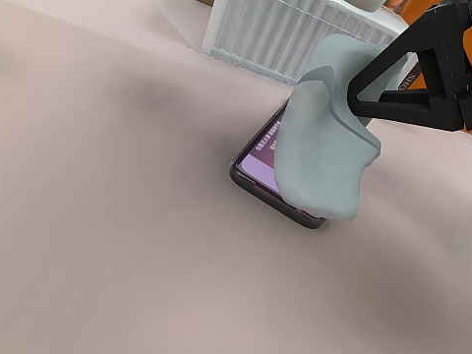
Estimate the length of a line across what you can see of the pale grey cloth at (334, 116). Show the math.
Real size ≈ 11.1 cm
Edges: (313, 214), (352, 37)
Size in pixels = √((352 - 313)² + (214 - 37)²) = 181 px
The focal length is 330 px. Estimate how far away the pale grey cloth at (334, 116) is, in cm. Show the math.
Depth = focal length · real size / size in pixels = 330 · 11.1 / 181 = 20.2 cm
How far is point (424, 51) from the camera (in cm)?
18.2
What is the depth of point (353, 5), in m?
0.316
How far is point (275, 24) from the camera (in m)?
0.312
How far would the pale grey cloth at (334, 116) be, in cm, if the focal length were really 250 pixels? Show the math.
Depth = focal length · real size / size in pixels = 250 · 11.1 / 181 = 15.3 cm
